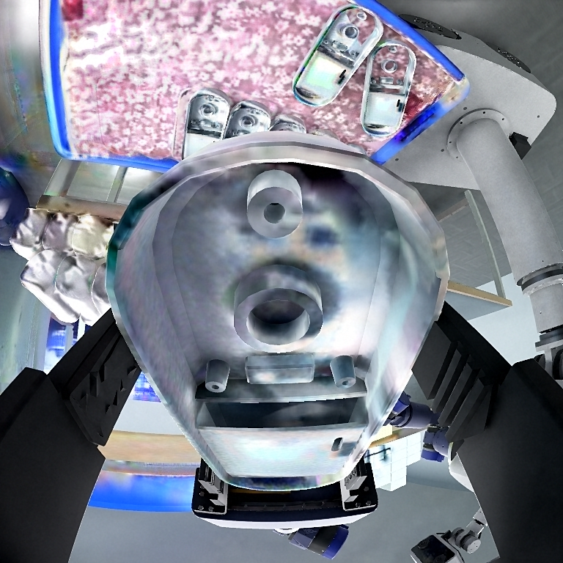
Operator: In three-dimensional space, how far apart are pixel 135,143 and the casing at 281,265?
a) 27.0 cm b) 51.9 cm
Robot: b
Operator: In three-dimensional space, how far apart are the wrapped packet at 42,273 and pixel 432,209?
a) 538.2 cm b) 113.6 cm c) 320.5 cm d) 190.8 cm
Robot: d
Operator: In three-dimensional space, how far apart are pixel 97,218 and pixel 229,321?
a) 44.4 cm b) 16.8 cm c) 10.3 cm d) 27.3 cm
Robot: a
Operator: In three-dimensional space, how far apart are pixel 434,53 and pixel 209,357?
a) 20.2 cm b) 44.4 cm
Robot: b
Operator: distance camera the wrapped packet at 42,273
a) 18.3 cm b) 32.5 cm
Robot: b
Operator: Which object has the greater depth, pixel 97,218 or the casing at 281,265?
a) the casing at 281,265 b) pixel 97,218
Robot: b
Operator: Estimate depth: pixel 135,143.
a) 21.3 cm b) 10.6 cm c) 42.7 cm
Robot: c
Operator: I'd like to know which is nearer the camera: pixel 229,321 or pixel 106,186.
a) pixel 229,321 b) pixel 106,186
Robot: a
